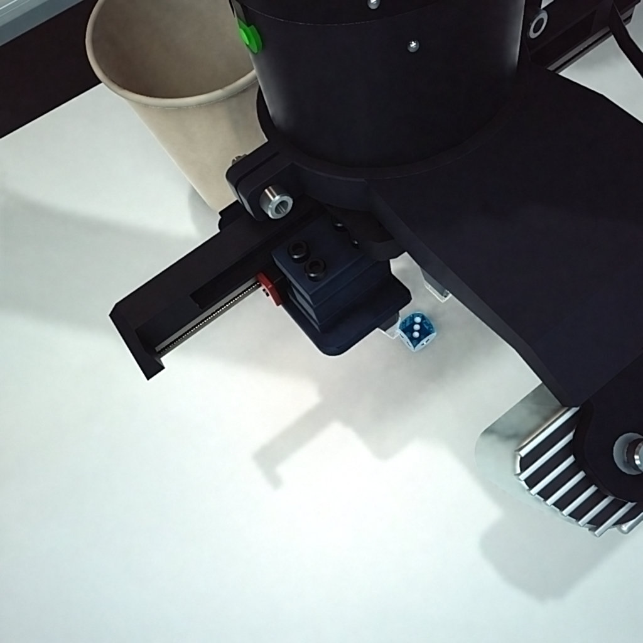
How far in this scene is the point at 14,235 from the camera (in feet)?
0.95

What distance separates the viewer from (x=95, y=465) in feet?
0.79

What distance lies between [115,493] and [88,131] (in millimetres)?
196

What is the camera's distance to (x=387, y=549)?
0.706ft

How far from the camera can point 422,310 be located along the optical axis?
0.25 metres

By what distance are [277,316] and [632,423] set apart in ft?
0.58

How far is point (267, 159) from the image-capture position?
0.408 ft

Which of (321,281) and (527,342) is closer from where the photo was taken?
(527,342)

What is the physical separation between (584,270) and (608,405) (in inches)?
0.95

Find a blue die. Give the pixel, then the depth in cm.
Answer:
(410,331), 23.1 cm

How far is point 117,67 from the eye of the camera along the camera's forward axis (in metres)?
0.21

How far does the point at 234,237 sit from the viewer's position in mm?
137

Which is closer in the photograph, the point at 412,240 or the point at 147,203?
the point at 412,240

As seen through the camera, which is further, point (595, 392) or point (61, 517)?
point (61, 517)

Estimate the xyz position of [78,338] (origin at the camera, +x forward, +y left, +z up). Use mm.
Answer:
(263, 115, -8)

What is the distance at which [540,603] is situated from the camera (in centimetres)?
20.2

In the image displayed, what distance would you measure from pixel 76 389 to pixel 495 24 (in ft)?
0.75

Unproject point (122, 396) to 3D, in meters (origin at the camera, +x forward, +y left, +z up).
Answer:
(0.250, 0.090, -0.034)
